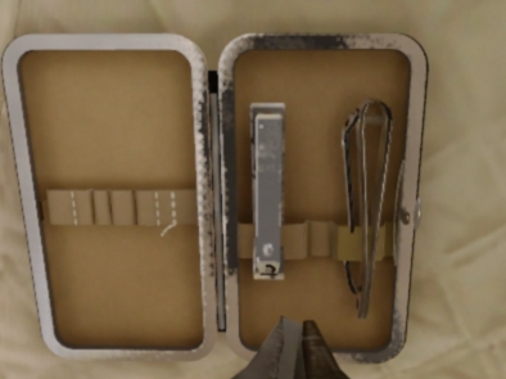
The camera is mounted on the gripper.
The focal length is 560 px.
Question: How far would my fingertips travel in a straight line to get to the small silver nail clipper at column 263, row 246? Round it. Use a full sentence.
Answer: From the end effector fingertips to the small silver nail clipper at column 263, row 246 it is 0.04 m.

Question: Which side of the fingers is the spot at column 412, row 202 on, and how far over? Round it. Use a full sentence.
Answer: The left/right displacement of the spot at column 412, row 202 relative to the tool tip is 0.03 m to the right.

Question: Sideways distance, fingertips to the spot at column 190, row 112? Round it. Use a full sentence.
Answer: Lining my fingers up with the spot at column 190, row 112 takes a sideways move of 0.03 m to the left.

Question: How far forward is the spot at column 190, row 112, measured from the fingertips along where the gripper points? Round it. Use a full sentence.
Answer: Projected onto the approach axis, the distance from the fingertips to the spot at column 190, row 112 comes to 0.06 m.

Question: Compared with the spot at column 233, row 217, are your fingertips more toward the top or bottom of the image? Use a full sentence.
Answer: The fingertips are nearer the bottom of the image than the spot at column 233, row 217.

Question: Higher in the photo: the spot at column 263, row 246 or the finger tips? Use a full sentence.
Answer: In the photo, the spot at column 263, row 246 appears higher than the finger tips.

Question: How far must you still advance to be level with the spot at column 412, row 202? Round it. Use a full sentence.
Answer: For the fingertips to be even with the spot at column 412, row 202, the arm must advance 0.04 m.

